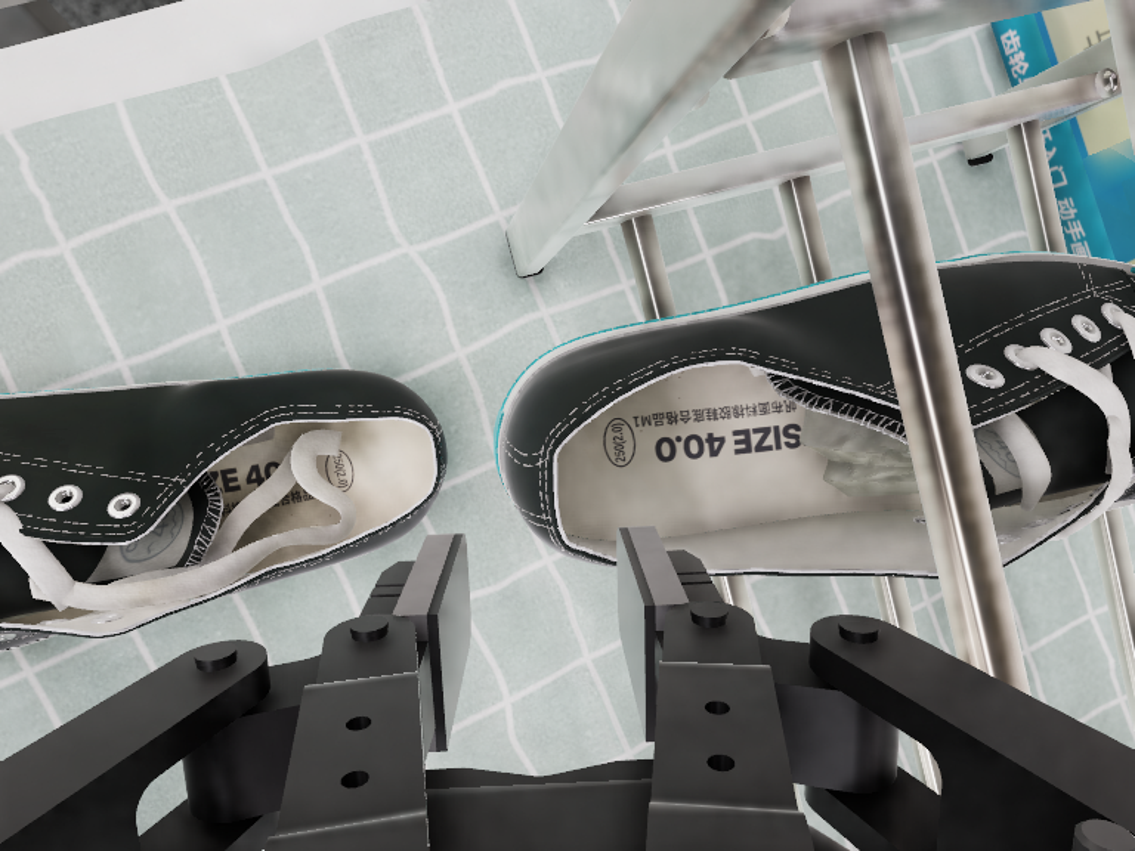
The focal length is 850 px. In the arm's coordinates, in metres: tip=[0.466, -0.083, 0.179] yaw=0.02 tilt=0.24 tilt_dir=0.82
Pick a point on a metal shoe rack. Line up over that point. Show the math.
Metal shoe rack: at (585, 166)
Spot straight below the gripper: (460, 476)
Error right in the picture ≈ 0.025 m
Error up in the picture ≈ 0.091 m
Picture right, in the arm's axes = (cos(yaw), sin(yaw)) = (cos(0.02), sin(0.02)) = (1.000, 0.020)
Picture up, in the arm's axes = (-sin(yaw), cos(yaw)) = (-0.020, 1.000)
Move = error right · picture right + error up · picture up = 0.025 · (1.000, 0.020) + 0.091 · (-0.020, 1.000) = (0.023, 0.091) m
New position = tip + move = (0.466, -0.083) + (0.023, 0.091) = (0.489, 0.008) m
Length of the move = √(0.023² + 0.091²) = 0.094 m
Already lined up (within 0.02 m)? 0.094 ≥ 0.02, so no
